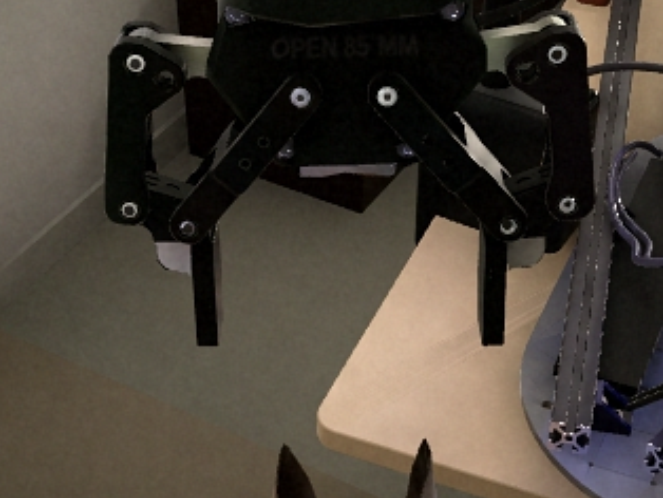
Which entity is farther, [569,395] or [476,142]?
[569,395]

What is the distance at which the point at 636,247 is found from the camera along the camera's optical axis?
1043 mm

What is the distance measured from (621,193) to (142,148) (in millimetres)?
765

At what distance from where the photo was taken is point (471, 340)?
1.05 meters

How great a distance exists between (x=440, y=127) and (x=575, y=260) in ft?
2.09

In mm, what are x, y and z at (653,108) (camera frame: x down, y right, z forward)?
(-116, 266, 1271)

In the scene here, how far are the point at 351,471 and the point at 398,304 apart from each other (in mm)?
1303

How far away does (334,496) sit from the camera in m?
2.31

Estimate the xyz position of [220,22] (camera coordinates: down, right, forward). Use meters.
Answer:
(-0.067, -0.033, 0.449)

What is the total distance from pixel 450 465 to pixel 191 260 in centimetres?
50.4

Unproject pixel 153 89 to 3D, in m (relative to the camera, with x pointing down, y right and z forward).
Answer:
(-0.048, -0.054, 0.451)

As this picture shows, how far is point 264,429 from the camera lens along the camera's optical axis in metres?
2.42

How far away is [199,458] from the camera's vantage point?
237.0cm

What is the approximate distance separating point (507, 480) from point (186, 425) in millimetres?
1522

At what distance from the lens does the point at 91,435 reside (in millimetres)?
2410

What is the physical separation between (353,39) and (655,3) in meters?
1.01

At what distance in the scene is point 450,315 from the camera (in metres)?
1.07

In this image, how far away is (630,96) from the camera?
4.038 ft

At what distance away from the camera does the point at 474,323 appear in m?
1.07
